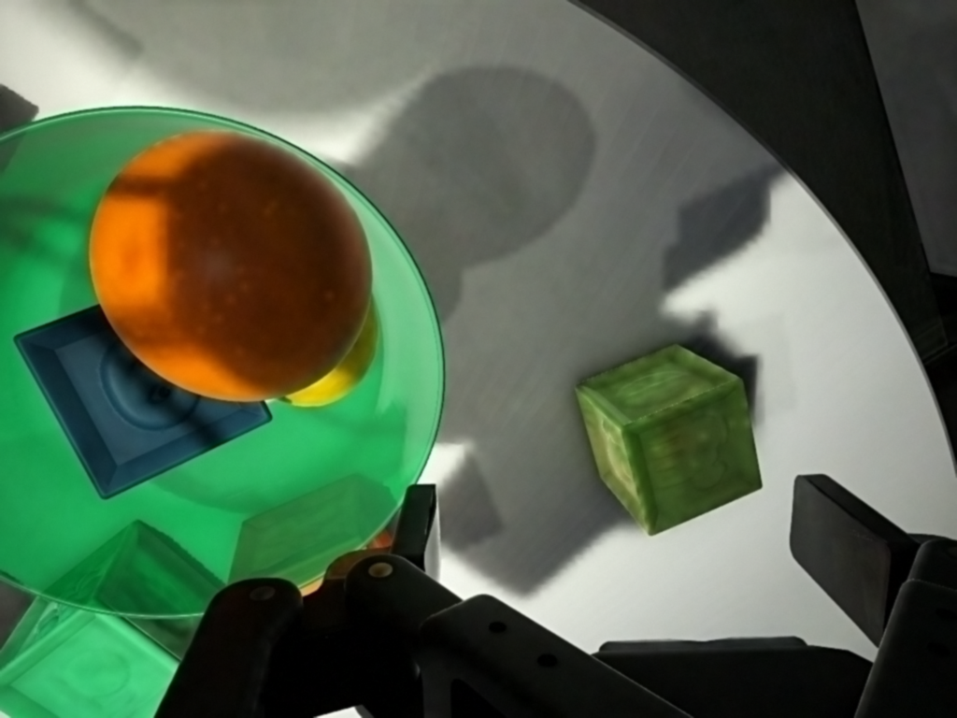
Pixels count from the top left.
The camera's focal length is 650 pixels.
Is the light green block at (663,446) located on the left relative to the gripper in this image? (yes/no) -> no
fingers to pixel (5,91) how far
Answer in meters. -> about 0.240 m
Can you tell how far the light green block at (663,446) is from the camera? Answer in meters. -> about 0.263 m
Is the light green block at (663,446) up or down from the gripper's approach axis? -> down
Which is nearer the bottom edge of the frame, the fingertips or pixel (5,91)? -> the fingertips
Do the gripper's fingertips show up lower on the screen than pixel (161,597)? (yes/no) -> no
